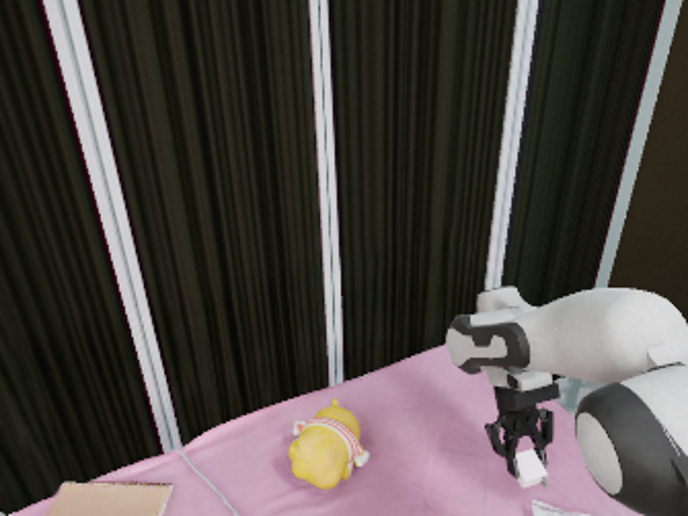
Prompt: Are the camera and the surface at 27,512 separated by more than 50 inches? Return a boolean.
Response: False

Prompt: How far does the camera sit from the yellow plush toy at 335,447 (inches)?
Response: I'd say 36.9 inches.

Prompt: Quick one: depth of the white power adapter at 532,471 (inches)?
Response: It's 34.1 inches away.

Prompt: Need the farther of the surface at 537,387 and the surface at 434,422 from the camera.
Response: My answer is the surface at 434,422.

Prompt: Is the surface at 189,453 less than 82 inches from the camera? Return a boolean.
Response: True

